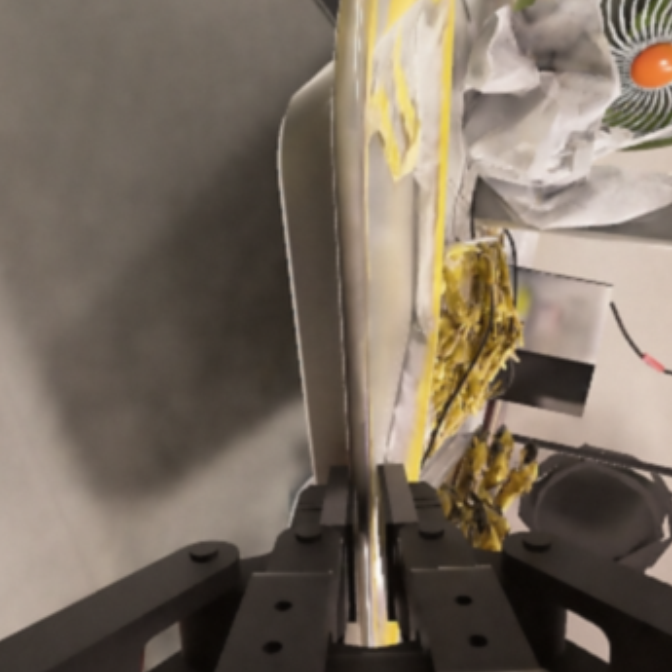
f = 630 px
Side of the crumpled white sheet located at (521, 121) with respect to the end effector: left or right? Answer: right
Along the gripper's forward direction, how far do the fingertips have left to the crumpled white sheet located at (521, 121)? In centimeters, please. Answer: ~36.2 cm
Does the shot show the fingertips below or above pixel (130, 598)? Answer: above
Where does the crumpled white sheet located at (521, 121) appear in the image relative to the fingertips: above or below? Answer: above
